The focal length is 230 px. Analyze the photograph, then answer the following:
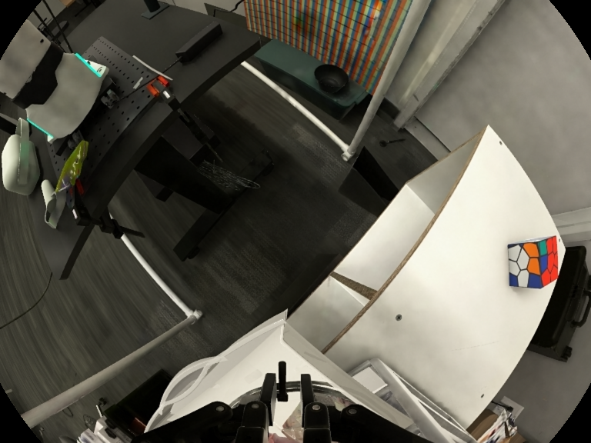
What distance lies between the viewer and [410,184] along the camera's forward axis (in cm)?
52.6

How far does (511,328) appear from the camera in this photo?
202mm

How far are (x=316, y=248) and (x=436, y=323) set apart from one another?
85.1cm

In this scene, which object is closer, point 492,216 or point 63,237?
point 492,216

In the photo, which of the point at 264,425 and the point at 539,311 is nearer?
the point at 264,425

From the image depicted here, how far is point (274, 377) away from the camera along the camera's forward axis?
0.131 m

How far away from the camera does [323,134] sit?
1132mm

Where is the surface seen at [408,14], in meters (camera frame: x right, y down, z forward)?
(0.233, -0.427, 0.303)

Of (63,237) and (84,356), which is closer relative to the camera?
(63,237)

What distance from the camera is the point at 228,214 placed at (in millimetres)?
1075

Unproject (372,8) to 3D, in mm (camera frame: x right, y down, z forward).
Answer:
(279, -776, 560)

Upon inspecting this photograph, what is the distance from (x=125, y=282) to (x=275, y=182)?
1.012 m

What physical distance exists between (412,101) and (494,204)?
0.882m

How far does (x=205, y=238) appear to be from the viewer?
3.479ft

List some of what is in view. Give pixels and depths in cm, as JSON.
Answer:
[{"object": "headset", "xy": [36, 173], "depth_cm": 27.2}, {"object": "black rectangular box", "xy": [207, 37], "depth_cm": 29.9}, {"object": "black bowl", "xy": [334, 75], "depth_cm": 93.4}, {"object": "colored puzzle cube", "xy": [535, 254], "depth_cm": 16.6}, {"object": "controller", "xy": [58, 205], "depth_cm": 25.2}]

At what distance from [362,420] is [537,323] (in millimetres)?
384

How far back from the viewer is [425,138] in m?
1.113

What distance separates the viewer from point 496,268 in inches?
8.44
